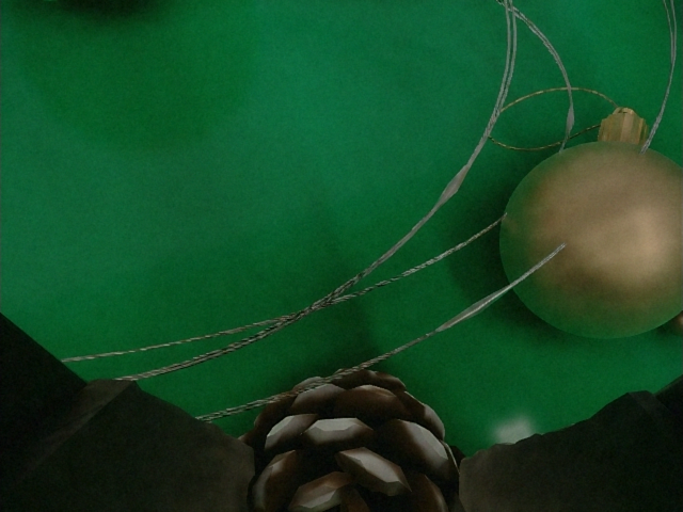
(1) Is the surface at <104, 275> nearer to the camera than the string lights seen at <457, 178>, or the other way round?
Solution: string lights seen at <457, 178>
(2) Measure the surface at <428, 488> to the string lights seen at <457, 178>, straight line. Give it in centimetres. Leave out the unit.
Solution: 4
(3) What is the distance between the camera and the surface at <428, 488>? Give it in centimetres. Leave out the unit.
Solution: 8
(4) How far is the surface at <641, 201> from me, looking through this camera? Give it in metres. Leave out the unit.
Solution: 0.09
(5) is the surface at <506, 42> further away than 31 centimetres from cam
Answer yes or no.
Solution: No
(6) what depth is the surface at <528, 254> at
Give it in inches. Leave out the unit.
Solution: 4
